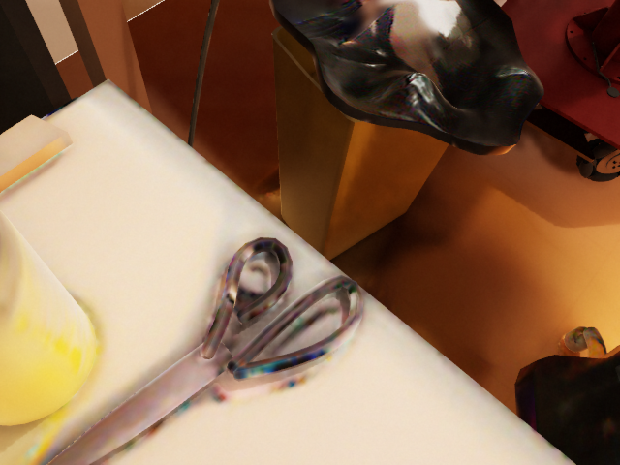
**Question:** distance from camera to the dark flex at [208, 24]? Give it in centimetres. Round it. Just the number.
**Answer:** 49

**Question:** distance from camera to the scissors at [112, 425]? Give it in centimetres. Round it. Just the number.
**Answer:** 28

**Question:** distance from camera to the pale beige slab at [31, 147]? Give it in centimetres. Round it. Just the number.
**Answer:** 34

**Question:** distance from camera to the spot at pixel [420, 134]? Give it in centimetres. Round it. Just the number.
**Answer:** 89

